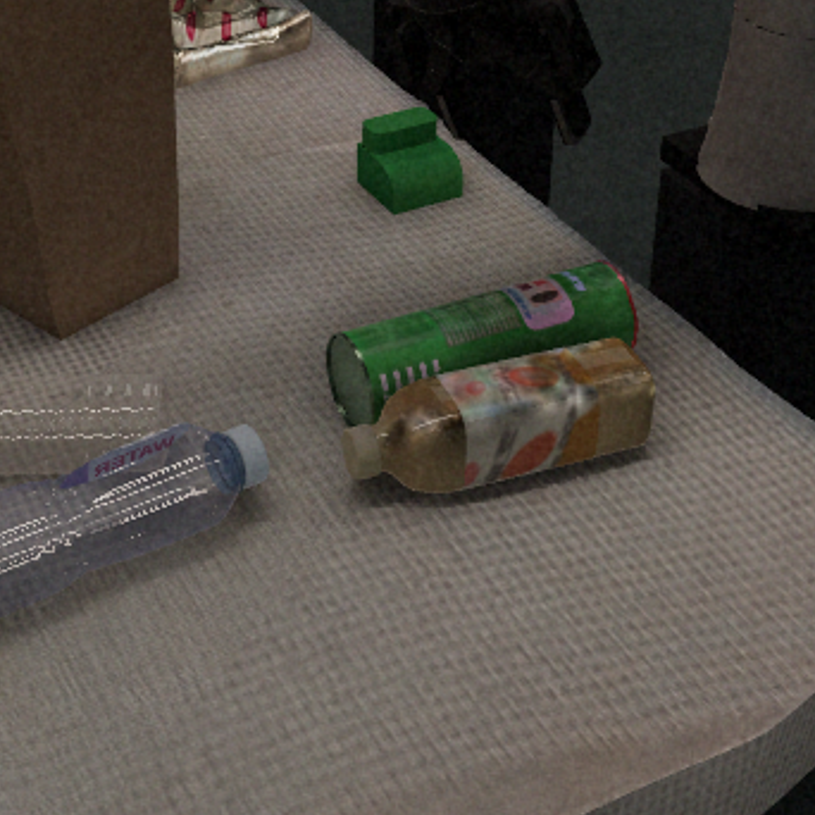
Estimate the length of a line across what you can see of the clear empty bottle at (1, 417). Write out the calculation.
True span ≈ 5.8 cm
Endpoints: (1, 377), (3, 474)
Span in the image = √((3 - 1)² + (474 - 377)²) = 97 px
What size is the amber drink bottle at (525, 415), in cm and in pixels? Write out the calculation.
True span ≈ 17.4 cm
Endpoints: (379, 448), (654, 386)
Span in the image = √((654 - 379)² + (448 - 386)²) = 282 px
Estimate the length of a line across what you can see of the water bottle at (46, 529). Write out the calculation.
True span ≈ 6.1 cm
Endpoints: (27, 481), (68, 585)
Span in the image = √((68 - 27)² + (585 - 481)²) = 112 px
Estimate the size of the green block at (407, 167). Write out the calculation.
True span ≈ 7.9 cm
Endpoints: (394, 112), (418, 209)
Span in the image = √((418 - 394)² + (209 - 112)²) = 100 px
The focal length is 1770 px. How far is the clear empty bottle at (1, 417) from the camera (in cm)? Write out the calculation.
Depth = focal length · true span / span in the image = 1770 · 5.8 / 97 = 105.8 cm
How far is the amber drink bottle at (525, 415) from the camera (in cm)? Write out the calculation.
Depth = focal length · true span / span in the image = 1770 · 17.4 / 282 = 109.2 cm
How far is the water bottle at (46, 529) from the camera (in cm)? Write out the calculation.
Depth = focal length · true span / span in the image = 1770 · 6.1 / 112 = 96.4 cm
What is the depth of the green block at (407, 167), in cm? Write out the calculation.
Depth = focal length · true span / span in the image = 1770 · 7.9 / 100 = 139.8 cm
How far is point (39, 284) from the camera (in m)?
1.175
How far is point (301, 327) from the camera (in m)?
1.216
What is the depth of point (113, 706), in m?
0.907
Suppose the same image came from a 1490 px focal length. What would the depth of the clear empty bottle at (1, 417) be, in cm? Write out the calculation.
Depth = focal length · true span / span in the image = 1490 · 5.8 / 97 = 89.1 cm
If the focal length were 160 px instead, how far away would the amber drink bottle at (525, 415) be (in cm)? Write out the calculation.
Depth = focal length · true span / span in the image = 160 · 17.4 / 282 = 9.9 cm
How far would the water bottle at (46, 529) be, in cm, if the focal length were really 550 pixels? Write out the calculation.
Depth = focal length · true span / span in the image = 550 · 6.1 / 112 = 30.0 cm
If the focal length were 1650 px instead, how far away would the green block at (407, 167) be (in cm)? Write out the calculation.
Depth = focal length · true span / span in the image = 1650 · 7.9 / 100 = 130.3 cm
